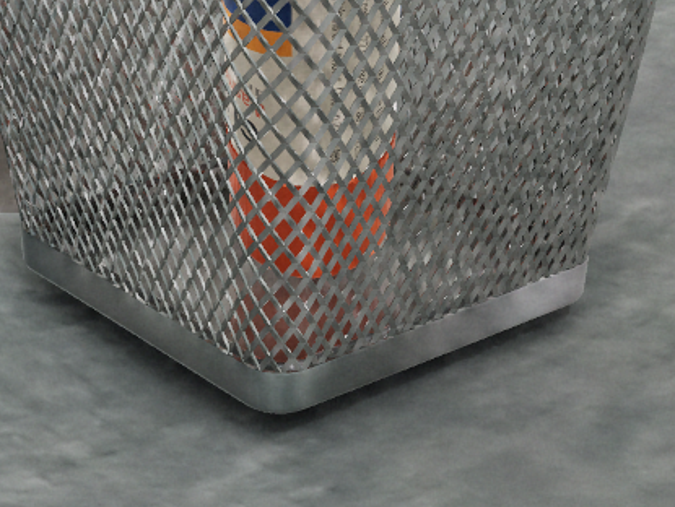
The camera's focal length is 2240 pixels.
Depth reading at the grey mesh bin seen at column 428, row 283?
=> ~33.6 cm.
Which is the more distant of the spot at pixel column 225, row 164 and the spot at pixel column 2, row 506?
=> The spot at pixel column 225, row 164.
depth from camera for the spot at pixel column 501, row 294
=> ~35.0 cm.
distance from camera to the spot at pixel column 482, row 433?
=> ~32.8 cm.
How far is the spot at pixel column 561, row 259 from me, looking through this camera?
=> ~35.7 cm.
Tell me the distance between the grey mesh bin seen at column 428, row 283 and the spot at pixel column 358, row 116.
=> ~2.7 cm.
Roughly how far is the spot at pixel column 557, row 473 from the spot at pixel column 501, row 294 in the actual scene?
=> ~4.3 cm.
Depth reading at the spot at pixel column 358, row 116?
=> ~33.4 cm.
